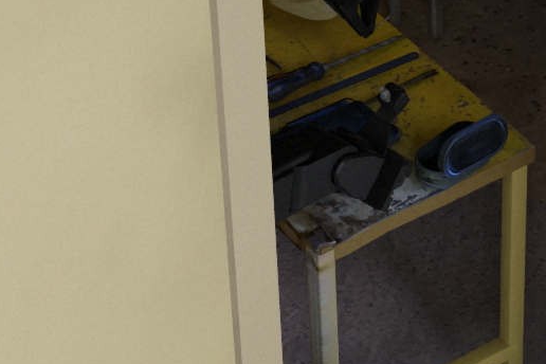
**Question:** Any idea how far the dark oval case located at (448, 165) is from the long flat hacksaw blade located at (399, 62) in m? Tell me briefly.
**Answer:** They're about 0.27 m apart.

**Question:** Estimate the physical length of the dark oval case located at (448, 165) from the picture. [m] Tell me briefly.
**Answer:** 0.13 m, roughly.

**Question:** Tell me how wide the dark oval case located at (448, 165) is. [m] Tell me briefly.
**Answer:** Around 0.07 m, I'd say.

